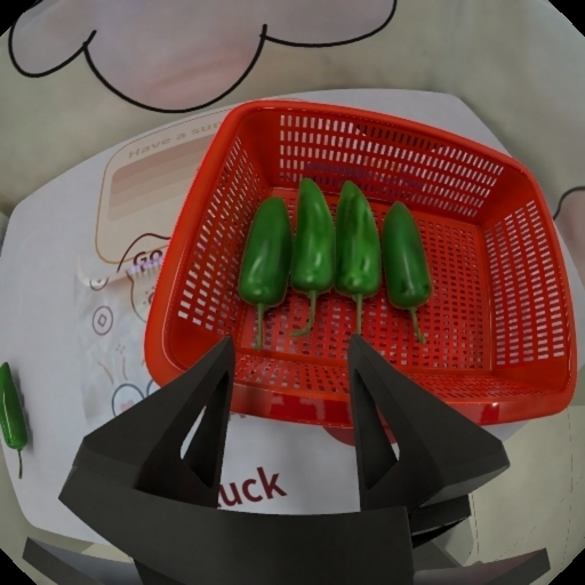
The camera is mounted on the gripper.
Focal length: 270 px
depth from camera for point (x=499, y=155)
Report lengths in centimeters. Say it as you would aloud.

Twenty centimetres.

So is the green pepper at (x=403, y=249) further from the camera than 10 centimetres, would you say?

Yes.

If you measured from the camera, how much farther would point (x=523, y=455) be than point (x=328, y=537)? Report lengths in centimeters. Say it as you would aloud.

Seventy-five centimetres.

